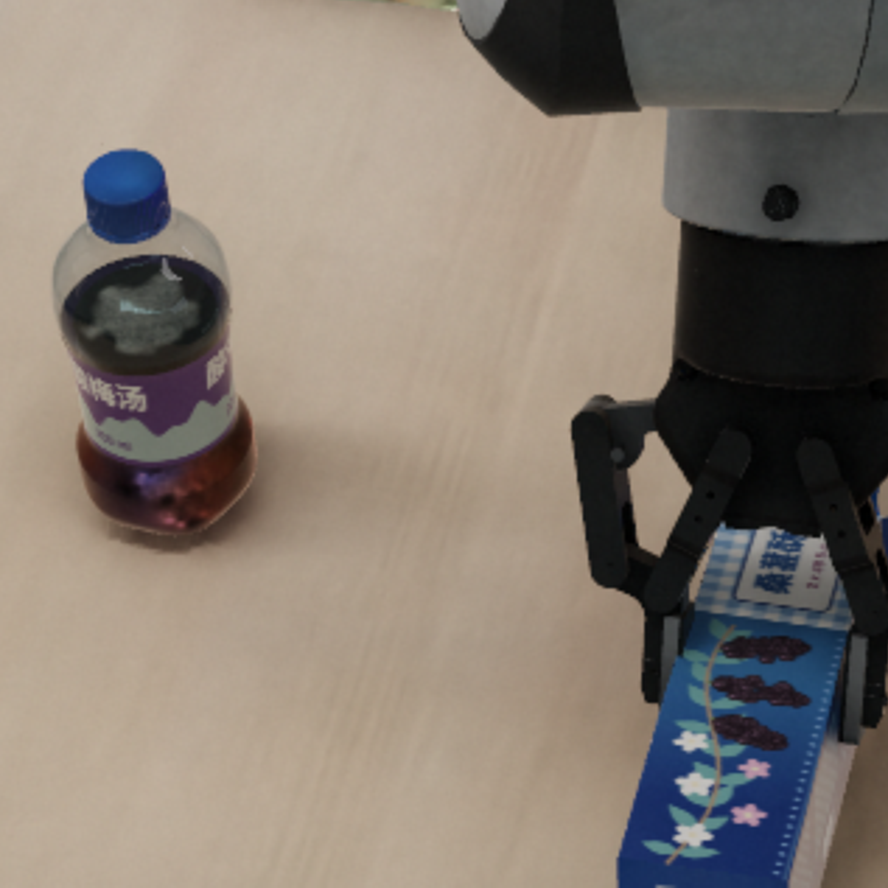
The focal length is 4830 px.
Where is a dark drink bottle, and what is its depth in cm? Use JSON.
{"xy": [163, 421], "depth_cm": 168.9}
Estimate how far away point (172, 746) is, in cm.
166.8
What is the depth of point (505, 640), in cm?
169.6
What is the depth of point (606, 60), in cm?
138.9
